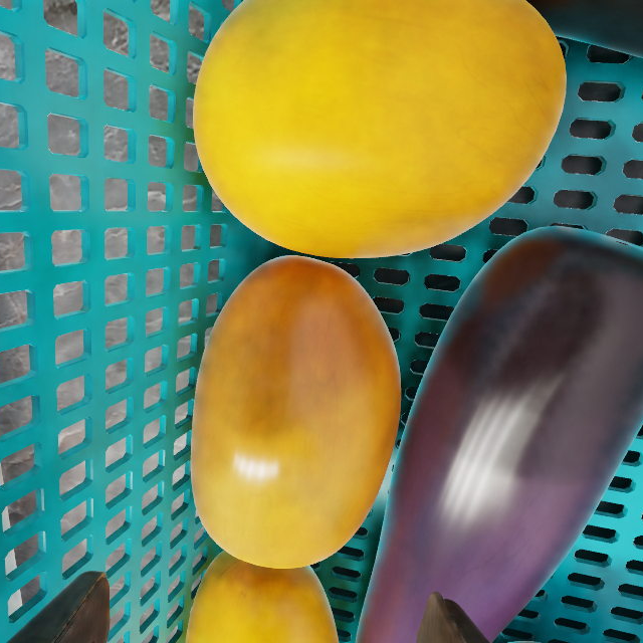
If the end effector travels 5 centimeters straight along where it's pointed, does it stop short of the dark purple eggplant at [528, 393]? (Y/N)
N
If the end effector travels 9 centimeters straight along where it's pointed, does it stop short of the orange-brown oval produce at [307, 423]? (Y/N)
N
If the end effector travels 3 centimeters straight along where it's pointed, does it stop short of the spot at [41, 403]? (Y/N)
N
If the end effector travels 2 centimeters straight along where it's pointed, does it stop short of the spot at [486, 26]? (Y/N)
Y
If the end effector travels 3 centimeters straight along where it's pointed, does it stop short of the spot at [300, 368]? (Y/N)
Y
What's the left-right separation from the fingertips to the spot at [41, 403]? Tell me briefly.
About 4.5 centimeters to the left, I think.
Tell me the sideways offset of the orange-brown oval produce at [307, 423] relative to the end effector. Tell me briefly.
Roughly 0.9 centimeters to the right.
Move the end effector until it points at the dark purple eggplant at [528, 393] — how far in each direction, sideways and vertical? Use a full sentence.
Move the gripper 5.8 centimeters to the right and 2.9 centimeters up.
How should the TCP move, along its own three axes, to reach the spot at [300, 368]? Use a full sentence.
Go 0.7 centimeters to the right, 3.0 centimeters up and 4.2 centimeters forward.
